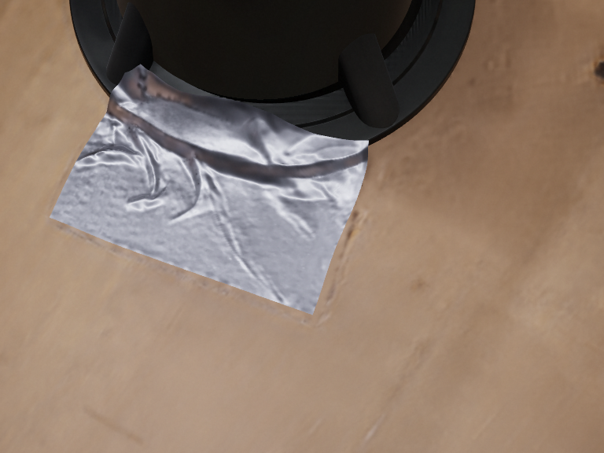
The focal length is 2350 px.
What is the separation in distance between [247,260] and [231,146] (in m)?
0.030

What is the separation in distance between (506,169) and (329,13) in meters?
0.067

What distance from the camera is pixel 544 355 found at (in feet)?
1.870

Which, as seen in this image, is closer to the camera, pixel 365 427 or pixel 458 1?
pixel 365 427

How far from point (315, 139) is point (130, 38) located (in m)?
0.053

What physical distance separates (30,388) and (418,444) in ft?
0.310

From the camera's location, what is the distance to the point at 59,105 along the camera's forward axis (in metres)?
0.601

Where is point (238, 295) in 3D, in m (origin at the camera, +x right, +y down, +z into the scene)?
(-0.016, 0.017, 0.578)

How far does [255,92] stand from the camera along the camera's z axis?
586 mm

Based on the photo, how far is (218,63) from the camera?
0.576m

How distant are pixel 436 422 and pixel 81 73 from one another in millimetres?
131

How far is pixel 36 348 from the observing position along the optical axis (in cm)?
57.4

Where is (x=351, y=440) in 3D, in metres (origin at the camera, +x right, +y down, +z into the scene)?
(0.012, 0.051, 0.562)

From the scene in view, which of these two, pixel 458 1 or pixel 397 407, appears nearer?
pixel 397 407

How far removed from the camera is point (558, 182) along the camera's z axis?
58.9 centimetres

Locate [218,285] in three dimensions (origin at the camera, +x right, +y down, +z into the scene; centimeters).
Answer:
(-2.1, 1.4, 58.0)

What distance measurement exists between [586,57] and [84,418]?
0.521 ft

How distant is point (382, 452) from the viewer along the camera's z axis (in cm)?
56.1

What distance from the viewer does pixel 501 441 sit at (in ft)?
1.841

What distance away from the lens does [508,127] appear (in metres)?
0.596
